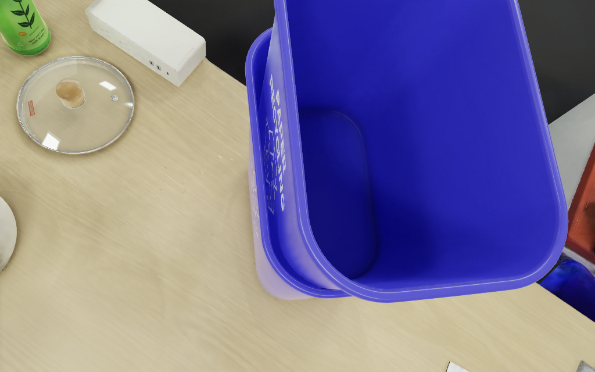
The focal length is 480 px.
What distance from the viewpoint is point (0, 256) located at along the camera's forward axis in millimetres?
625

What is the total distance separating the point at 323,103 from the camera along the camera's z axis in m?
0.64

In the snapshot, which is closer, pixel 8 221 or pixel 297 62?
pixel 297 62

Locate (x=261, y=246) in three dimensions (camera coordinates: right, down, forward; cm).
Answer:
(-4.2, 6.9, 54.8)

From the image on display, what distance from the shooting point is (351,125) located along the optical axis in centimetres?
66.5

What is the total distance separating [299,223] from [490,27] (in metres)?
0.25

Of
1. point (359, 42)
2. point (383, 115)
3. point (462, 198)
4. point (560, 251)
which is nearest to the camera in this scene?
point (560, 251)

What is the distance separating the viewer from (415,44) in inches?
19.73

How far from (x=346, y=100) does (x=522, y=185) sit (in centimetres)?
30.2

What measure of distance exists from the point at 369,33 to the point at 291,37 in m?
0.08

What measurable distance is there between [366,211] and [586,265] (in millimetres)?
735

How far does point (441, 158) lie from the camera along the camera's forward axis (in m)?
0.49

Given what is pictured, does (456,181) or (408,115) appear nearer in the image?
(456,181)

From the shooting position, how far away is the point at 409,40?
502mm

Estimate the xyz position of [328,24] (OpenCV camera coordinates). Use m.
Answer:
(0.031, -0.162, 0.479)

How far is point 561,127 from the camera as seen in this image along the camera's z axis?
1452mm

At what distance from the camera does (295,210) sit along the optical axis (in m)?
0.31
